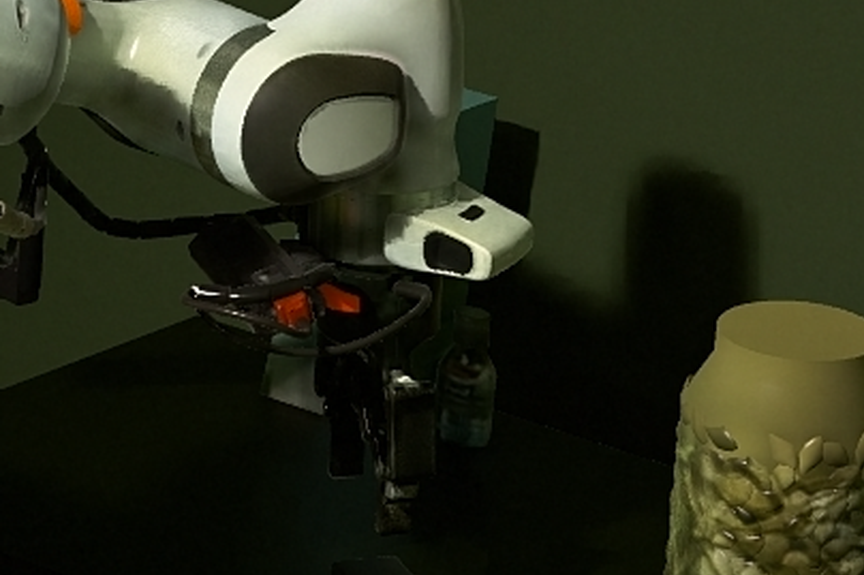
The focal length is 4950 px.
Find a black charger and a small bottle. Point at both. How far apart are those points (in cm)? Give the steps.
Black charger: at (386, 573), depth ≈ 299.4 cm
Small bottle: at (471, 340), depth ≈ 324.2 cm
Gap across the image ≈ 16.2 cm
Depth gap = 324.2 - 299.4 = 24.8 cm
Straight-line distance = sqrt(gap across the image^2 + depth gap^2) = sqrt(16.2^2 + 24.8^2) = 29.6 cm
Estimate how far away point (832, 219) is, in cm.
317.3
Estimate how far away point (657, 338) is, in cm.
328.0
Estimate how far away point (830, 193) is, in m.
3.168
